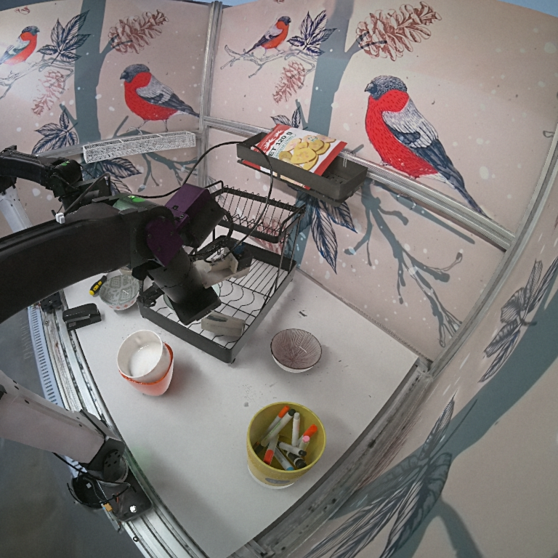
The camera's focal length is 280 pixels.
Compared to the black wall shelf basket at (346, 173), how much farther from the lens is the black dish rack at (264, 254)?
A. 23.4 cm
B. 36.5 cm
=> A.
Compared to the green patterned bowl at (115, 296), how much farther from the lens is the white wire mesh basket at (155, 148)?
A. 5.2 cm
B. 10.0 cm
C. 19.2 cm
D. 36.7 cm
=> C.
Compared to the surface at (185, 261), how much farther from the lens is the surface at (460, 256)?
A. 55.1 cm
B. 15.3 cm
C. 35.9 cm
D. 23.4 cm
=> D.
Compared to the surface at (396, 374), how much farther from the lens is the surface at (145, 188)?
A. 423.2 cm
B. 42.3 cm
C. 196.5 cm
D. 91.2 cm
=> B.
